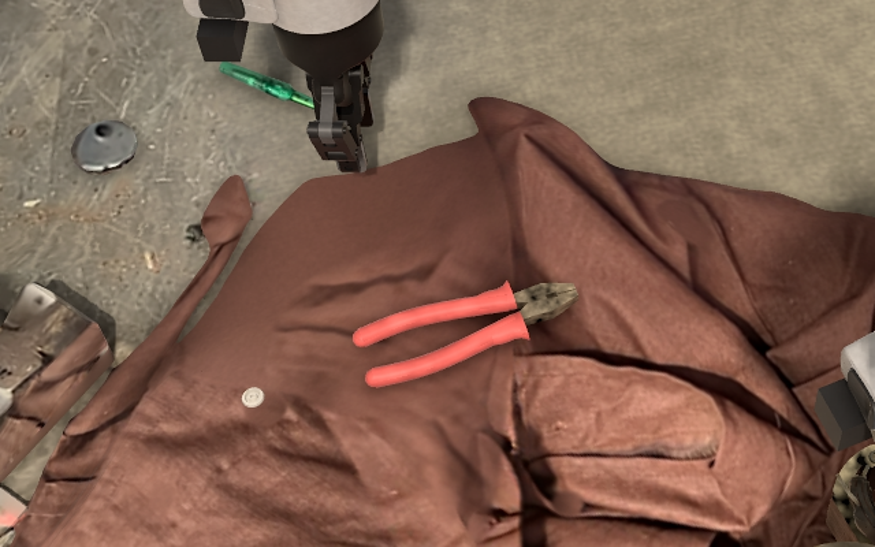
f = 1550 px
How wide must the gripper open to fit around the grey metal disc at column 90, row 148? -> approx. 0.06 metres
